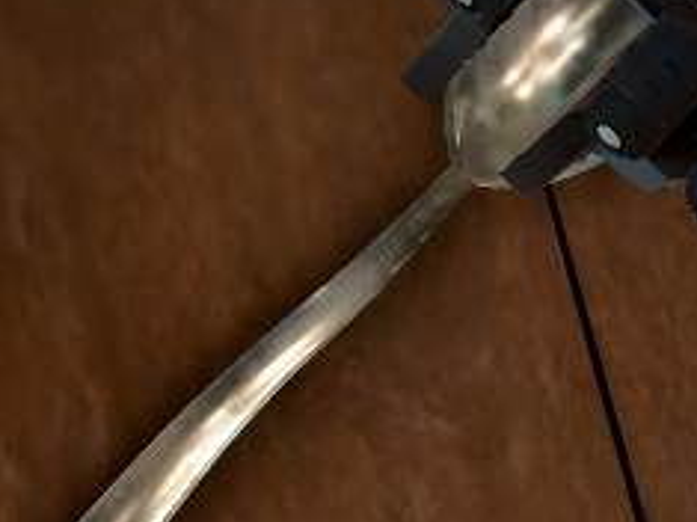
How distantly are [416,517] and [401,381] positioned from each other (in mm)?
26

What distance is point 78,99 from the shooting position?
68.3cm

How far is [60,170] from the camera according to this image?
678 millimetres

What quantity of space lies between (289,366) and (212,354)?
0.02 m

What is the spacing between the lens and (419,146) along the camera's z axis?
2.290ft

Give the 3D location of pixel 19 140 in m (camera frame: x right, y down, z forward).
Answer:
(-0.061, -0.022, 0.677)

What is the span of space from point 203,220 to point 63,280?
2.9 cm

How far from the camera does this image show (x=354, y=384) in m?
0.68

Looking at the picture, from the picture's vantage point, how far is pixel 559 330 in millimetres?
695

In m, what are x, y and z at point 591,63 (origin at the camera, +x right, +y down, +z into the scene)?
(0.047, -0.038, 0.708)

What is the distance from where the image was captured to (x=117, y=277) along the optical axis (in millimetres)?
675

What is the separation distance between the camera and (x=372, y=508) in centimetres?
67.5

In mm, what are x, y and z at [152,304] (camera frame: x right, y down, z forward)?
(-36, 8, 675)

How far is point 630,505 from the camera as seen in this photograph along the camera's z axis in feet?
2.26

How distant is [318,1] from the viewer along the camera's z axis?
701 millimetres
